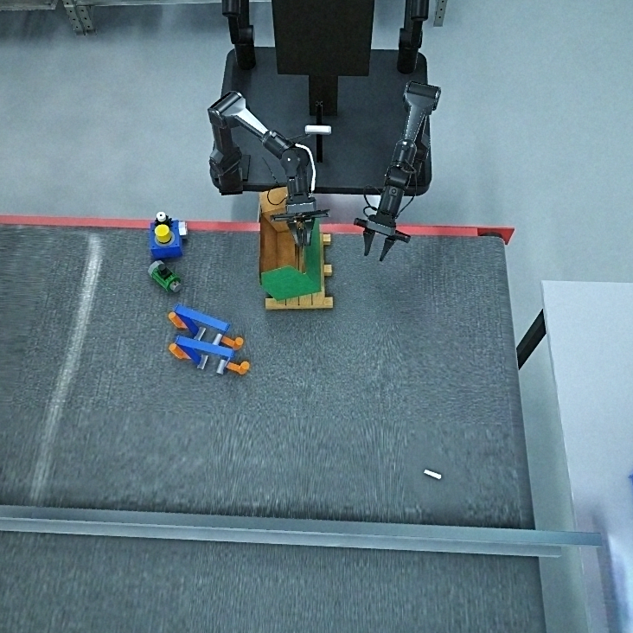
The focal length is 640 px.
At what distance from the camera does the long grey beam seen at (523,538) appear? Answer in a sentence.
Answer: Relative to the camera, the long grey beam seen at (523,538) sits at a depth of 1.55 metres.
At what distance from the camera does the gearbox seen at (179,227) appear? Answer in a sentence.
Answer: Relative to the camera, the gearbox seen at (179,227) sits at a depth of 1.99 metres.
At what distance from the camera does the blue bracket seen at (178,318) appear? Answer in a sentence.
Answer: Relative to the camera, the blue bracket seen at (178,318) sits at a depth of 1.85 metres.
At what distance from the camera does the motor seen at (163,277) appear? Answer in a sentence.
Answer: Relative to the camera, the motor seen at (163,277) sits at a depth of 1.90 metres.
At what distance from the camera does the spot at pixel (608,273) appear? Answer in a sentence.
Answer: Relative to the camera, the spot at pixel (608,273) sits at a depth of 2.87 metres.
